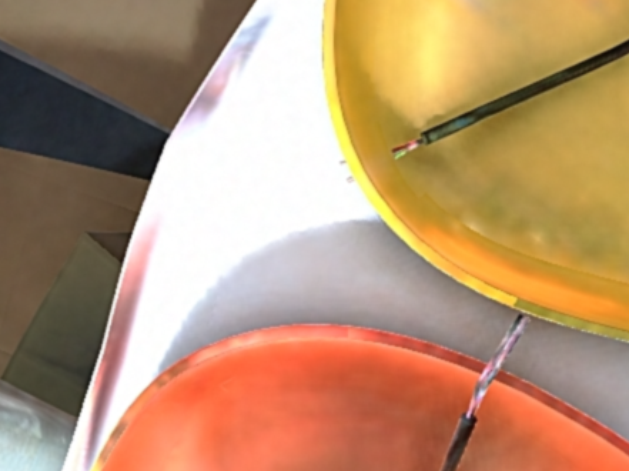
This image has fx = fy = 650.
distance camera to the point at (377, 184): 4.5 in
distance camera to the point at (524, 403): 4.7 in
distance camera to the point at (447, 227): 5.0 in
